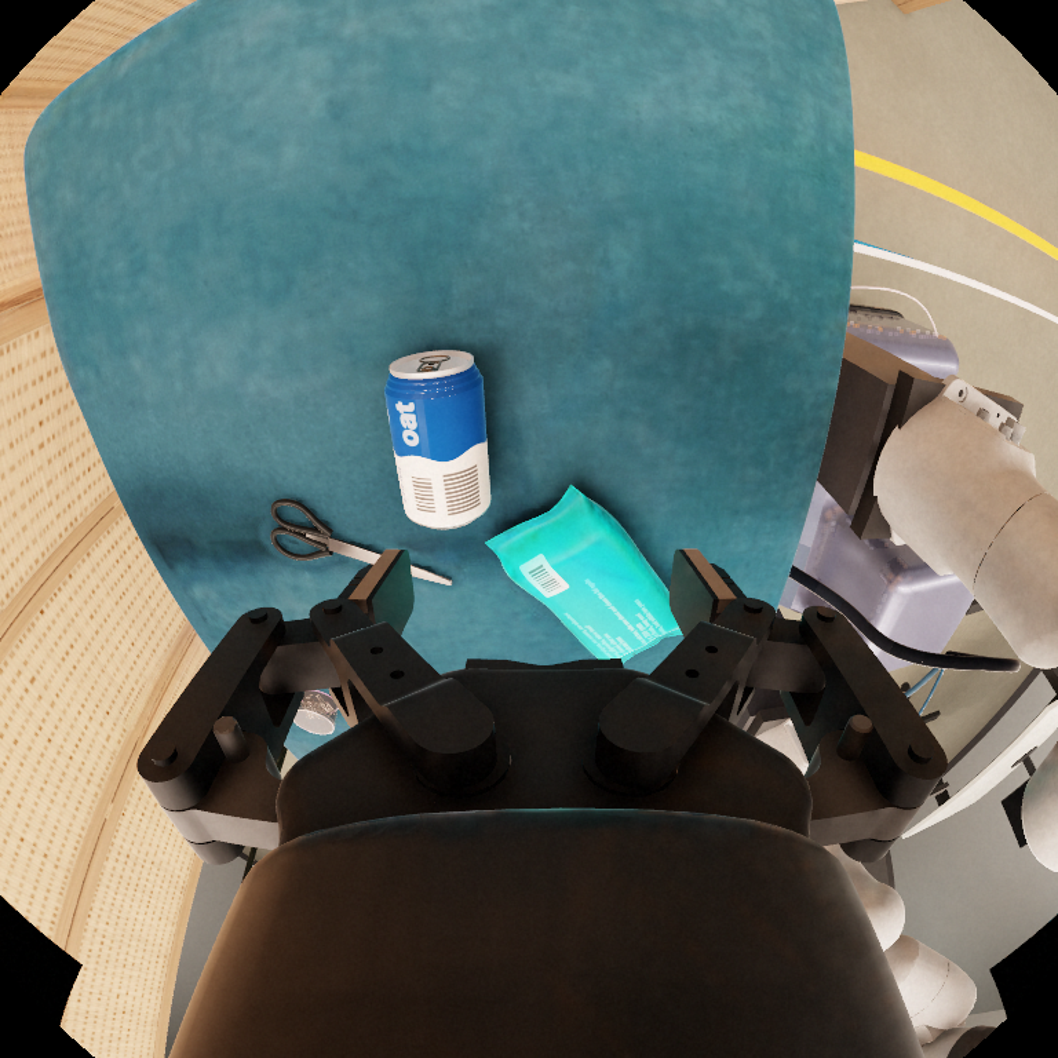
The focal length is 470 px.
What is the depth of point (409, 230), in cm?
26.1
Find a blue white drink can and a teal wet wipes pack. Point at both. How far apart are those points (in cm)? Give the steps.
Blue white drink can: at (451, 491), depth: about 30.6 cm
Teal wet wipes pack: at (577, 583), depth: about 38.5 cm
Offset across the image: about 11.5 cm
Depth offset = 38.5 - 30.6 = 7.9 cm
Distance = sqrt(offset across the image^2 + depth offset^2) = sqrt(11.5^2 + 7.9^2) = 14.0 cm
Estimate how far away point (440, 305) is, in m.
0.293
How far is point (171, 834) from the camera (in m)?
0.866
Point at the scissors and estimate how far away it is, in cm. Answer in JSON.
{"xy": [338, 546], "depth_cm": 40.4}
